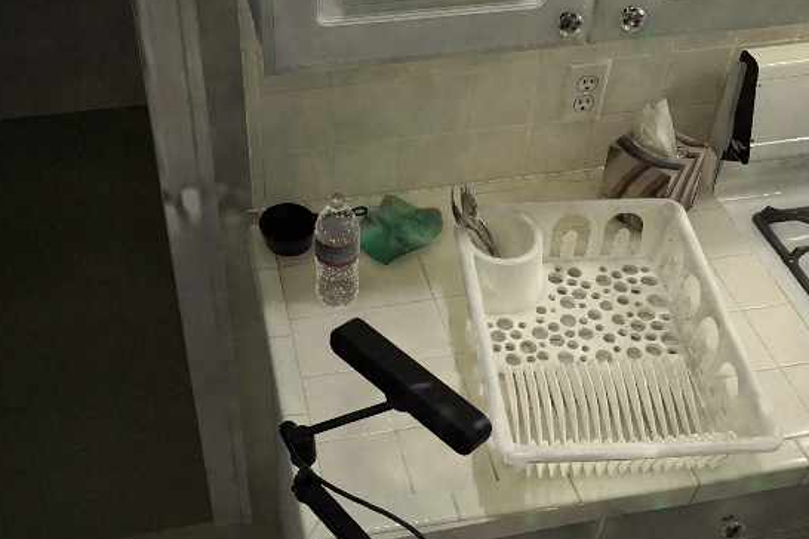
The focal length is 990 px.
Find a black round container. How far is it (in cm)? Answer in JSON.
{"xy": [282, 240], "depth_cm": 156.1}
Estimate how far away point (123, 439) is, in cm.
237.8
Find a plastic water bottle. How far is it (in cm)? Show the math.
Pixel: (340, 231)
Edges: (315, 250), (360, 250)
Apparent span = 360 - 315 = 45 px
Actual span ≈ 6.2 cm
Depth = focal length × actual span / apparent span = 990 × 6.2 / 45 = 136.4 cm
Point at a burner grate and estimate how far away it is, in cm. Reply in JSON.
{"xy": [786, 213], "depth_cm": 161.9}
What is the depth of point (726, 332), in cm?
129.1
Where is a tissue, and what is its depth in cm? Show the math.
Pixel: (657, 126)
Edges: (647, 105), (657, 155)
Apparent span = √((657 - 647)² + (155 - 105)²) = 51 px
Actual span ≈ 8.0 cm
Depth = focal length × actual span / apparent span = 990 × 8.0 / 51 = 155.3 cm
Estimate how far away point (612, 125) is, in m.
1.659
